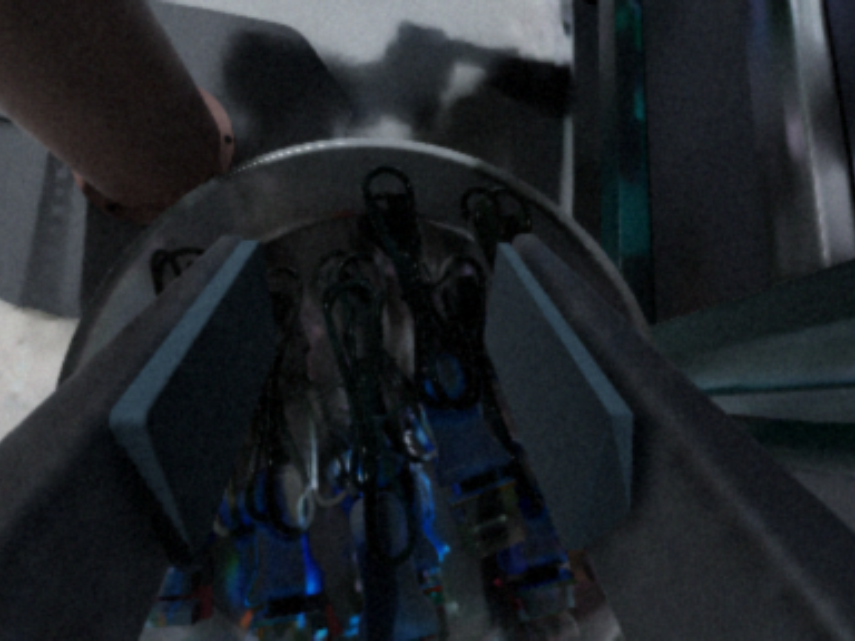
What move in the plane perpendicular to the gripper's axis makes the tool tip face the adapter at pixel (482, 513) head-on, in mm?
42 mm right, then 129 mm down.

if the hand moves 100 mm straight ahead, does it still fall short of the adapter at pixel (482, 513)
(Y/N)
N.

the spot at pixel (820, 25) less than 400 mm from the end effector fingertips
(Y/N)
Y.

